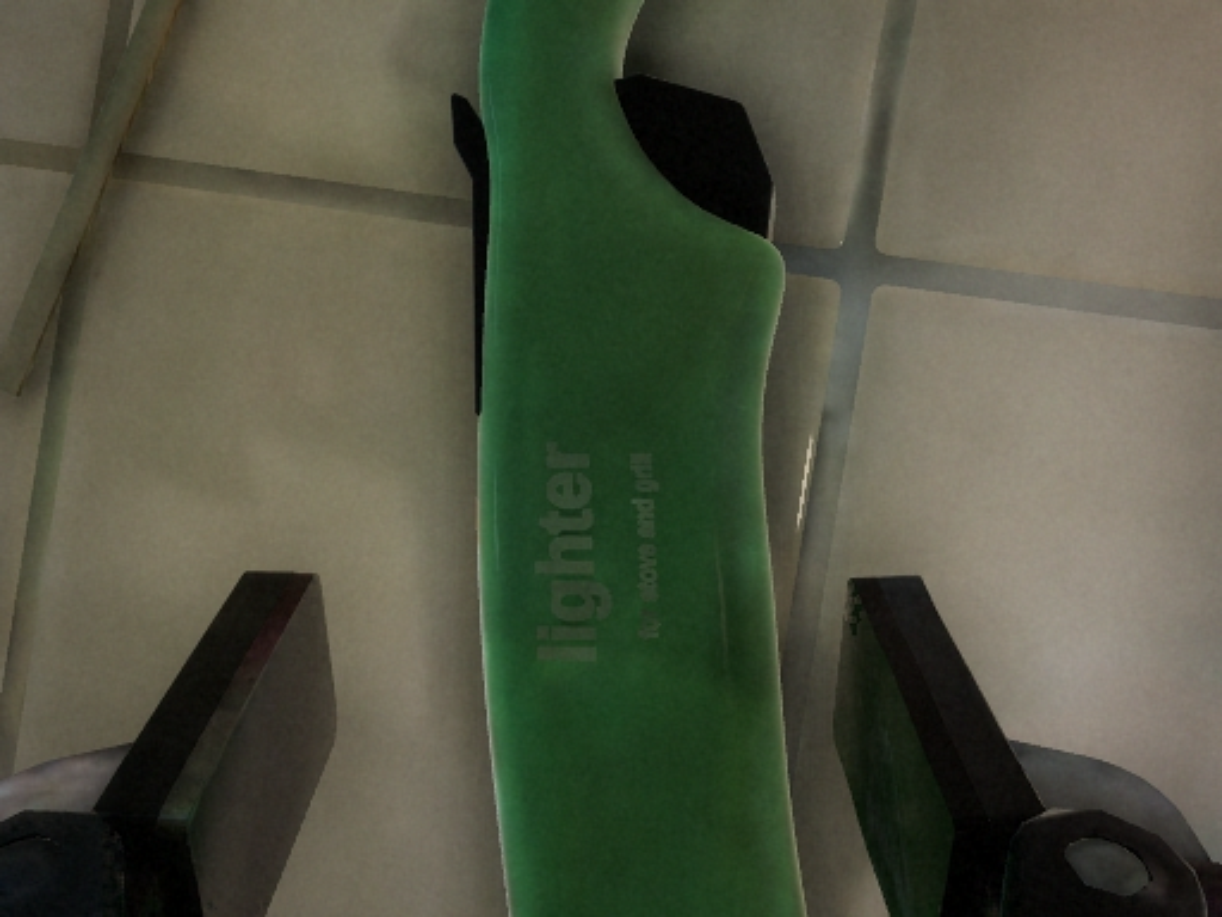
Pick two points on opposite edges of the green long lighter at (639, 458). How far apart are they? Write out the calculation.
Physical size ≈ 3.3 cm
Endpoints: (477, 468), (761, 452)
Size in the image = sqrt((761 - 477)^2 + (468 - 452)^2) = 284 px
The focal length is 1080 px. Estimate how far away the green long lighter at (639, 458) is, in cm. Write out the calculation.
Distance from the camera = focal length * physical size / size in the image = 1080 * 3.3 / 284 = 12.5 cm
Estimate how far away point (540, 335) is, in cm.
12.4
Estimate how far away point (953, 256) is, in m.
0.141
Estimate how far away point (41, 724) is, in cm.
15.8
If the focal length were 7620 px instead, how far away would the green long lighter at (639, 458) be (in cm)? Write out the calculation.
Distance from the camera = focal length * physical size / size in the image = 7620 * 3.3 / 284 = 88.5 cm
